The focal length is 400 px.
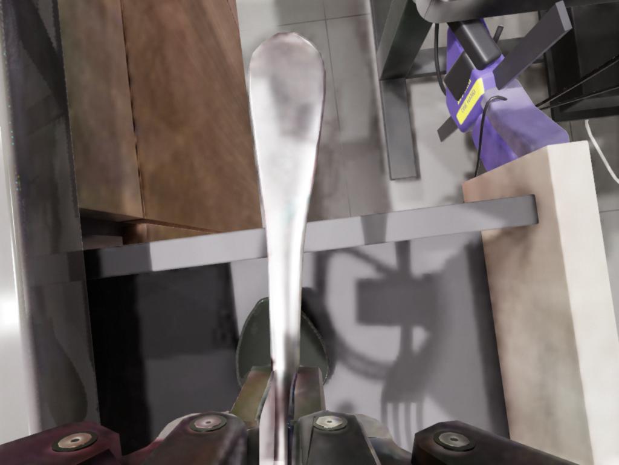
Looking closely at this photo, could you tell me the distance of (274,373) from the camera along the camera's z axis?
100mm

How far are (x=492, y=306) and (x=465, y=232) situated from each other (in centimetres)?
9.3

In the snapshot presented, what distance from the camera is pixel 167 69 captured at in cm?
38.9

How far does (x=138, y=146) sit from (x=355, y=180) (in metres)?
0.802

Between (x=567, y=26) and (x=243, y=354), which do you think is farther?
(x=243, y=354)

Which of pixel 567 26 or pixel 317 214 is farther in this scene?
pixel 317 214

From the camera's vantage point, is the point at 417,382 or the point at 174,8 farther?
the point at 174,8

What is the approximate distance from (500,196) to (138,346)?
0.813 feet

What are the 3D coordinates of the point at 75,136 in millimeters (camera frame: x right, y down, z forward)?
(-128, -52, 216)

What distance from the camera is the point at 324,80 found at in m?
0.108

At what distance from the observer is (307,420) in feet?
0.211

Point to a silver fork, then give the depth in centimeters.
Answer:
[292,63], 10.8 centimeters

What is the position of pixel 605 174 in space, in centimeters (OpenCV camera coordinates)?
(78.1, -15.4, 104.4)

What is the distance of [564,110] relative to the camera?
36.17 inches

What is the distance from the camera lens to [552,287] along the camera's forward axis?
191mm

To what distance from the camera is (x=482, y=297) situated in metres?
0.262

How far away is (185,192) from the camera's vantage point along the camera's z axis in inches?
15.58

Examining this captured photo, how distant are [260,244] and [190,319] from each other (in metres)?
0.102
